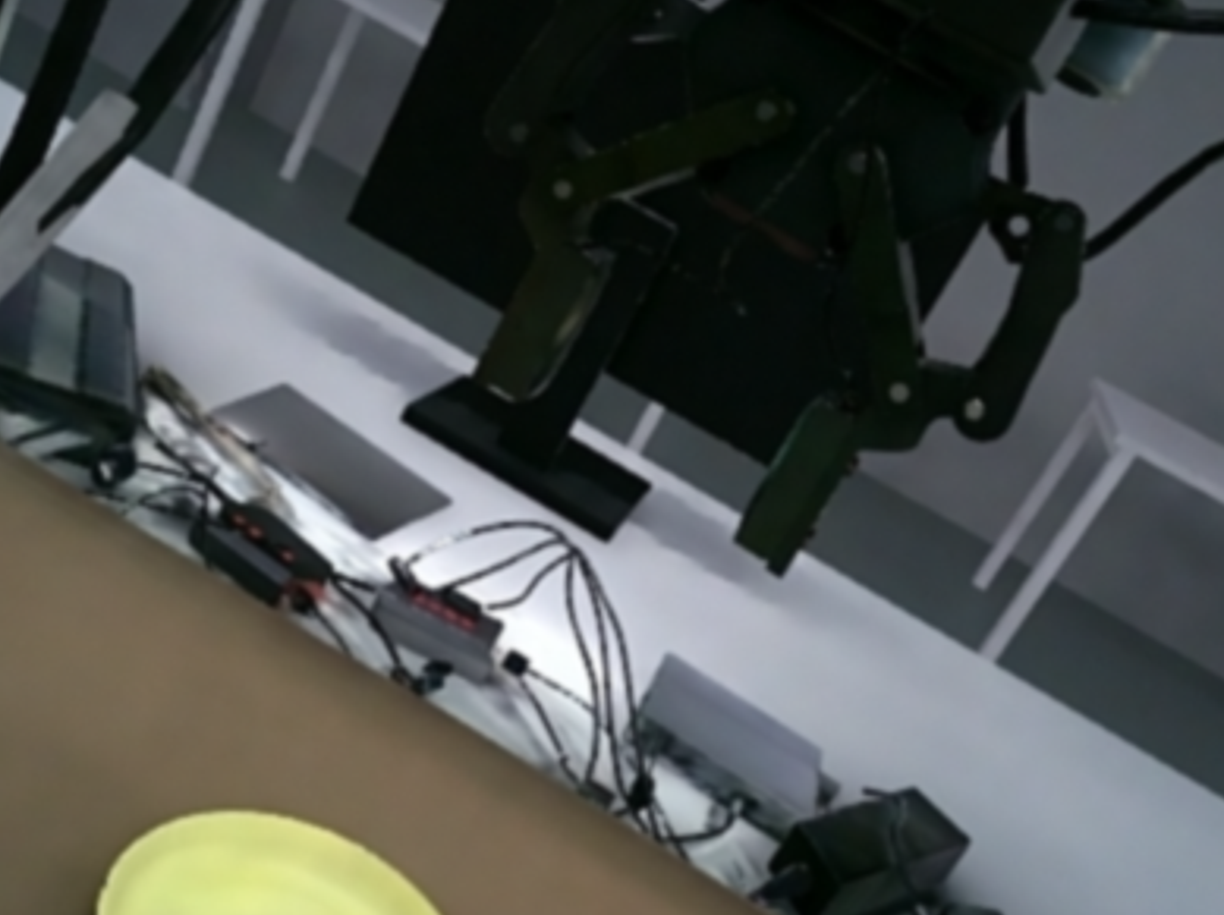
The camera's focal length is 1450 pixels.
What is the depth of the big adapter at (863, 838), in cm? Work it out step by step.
True span ≈ 7.1 cm
Edge pixels: (851, 805), (886, 901)
Apparent span = √((886 − 851)² + (901 − 805)²) = 102 px
Distance from the camera = focal length × true span ÷ apparent span = 1450 × 7.1 ÷ 102 = 100.9 cm
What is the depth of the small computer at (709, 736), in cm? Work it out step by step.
True span ≈ 15.0 cm
Edge pixels: (645, 693), (814, 806)
Apparent span = √((814 − 645)² + (806 − 693)²) = 203 px
Distance from the camera = focal length × true span ÷ apparent span = 1450 × 15.0 ÷ 203 = 107.1 cm
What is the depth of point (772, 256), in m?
1.350
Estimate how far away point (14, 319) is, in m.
1.110
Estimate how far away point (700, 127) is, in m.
0.361
